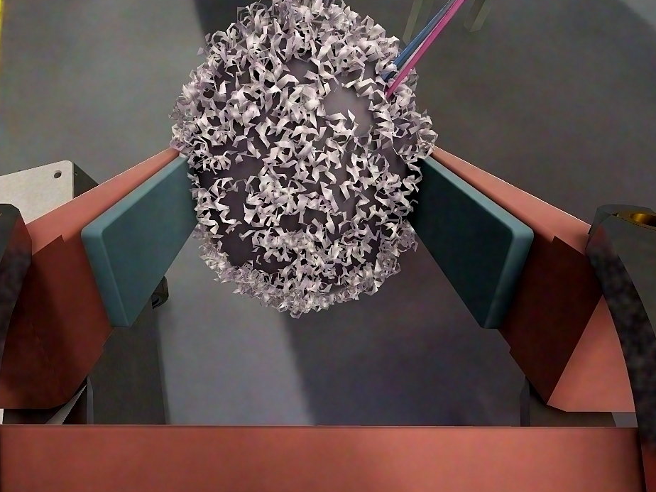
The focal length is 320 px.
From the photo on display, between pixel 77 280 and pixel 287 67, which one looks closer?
pixel 77 280

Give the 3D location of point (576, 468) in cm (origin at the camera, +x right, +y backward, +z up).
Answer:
(1.4, -2.1, -1.3)

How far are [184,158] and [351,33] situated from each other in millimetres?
51

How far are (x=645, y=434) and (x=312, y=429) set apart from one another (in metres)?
0.02

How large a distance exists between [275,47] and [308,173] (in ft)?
0.10

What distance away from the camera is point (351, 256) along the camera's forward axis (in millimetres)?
93

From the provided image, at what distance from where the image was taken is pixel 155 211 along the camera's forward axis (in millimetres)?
62

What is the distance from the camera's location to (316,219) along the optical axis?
0.08 meters

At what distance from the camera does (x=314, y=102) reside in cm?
7.0

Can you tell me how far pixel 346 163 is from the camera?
0.08 meters

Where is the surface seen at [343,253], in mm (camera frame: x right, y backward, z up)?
(4, -91, -1)

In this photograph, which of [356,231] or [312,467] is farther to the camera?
[356,231]

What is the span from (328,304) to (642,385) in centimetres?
8.6

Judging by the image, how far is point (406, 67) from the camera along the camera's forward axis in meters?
0.07

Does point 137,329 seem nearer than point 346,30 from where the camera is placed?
No

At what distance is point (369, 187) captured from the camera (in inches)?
3.27

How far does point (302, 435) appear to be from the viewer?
21 millimetres

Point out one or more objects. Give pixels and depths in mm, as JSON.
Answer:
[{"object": "scourer", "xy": [332, 139], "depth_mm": 76}]
